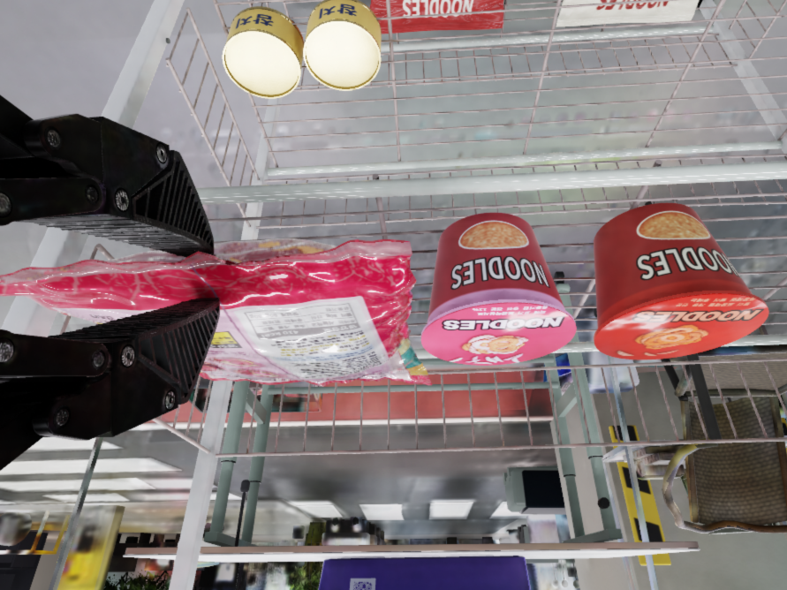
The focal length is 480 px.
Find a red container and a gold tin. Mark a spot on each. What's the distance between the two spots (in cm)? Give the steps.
Red container: pixel (656, 312), depth ~ 26.7 cm
Gold tin: pixel (335, 25), depth ~ 44.1 cm
Offset in the image plane ~ 32.1 cm
Depth offset = 44.1 - 26.7 = 17.4 cm
Total distance = sqrt(offset in the image plane**2 + depth offset**2) = sqrt(32.1**2 + 17.4**2) = 36.5 cm
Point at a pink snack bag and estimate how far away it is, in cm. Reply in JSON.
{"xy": [344, 328], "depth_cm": 21.4}
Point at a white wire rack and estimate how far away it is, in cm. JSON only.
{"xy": [126, 86], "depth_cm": 34.1}
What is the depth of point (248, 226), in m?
0.584
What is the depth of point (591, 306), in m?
0.420
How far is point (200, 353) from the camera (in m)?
0.166
